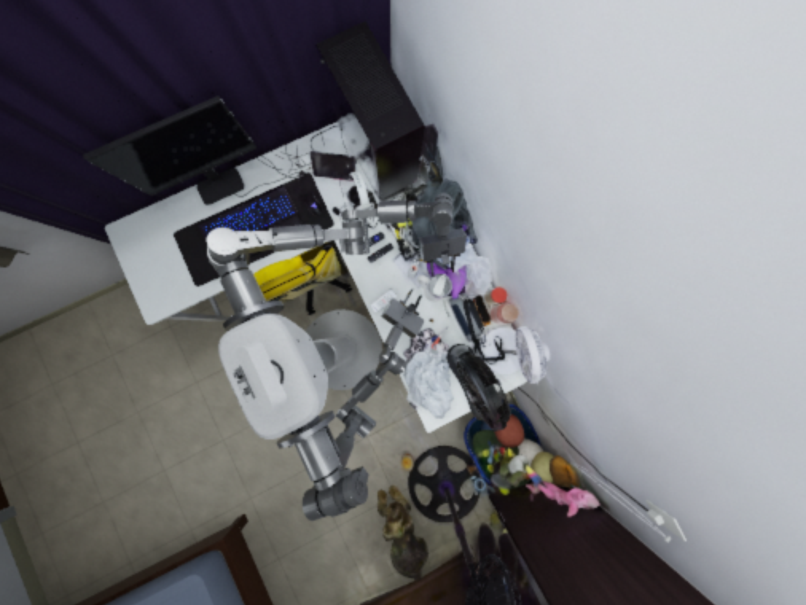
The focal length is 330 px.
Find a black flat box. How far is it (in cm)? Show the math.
Location: (343, 166)
Edge pixels: (310, 163), (355, 168)
Size in pixels = √((355 − 310)² + (168 − 163)²) = 45 px
Physical size ≈ 21.9 cm
Distance from the camera = focal length × physical size ÷ size in pixels = 330 × 21.9 ÷ 45 = 160.6 cm
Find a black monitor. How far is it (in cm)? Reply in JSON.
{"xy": [137, 153], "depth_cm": 124.5}
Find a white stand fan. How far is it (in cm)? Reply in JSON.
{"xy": [516, 341], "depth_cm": 135.3}
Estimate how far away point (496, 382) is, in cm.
125.7
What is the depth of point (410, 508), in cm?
217.8
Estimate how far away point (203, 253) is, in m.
1.603
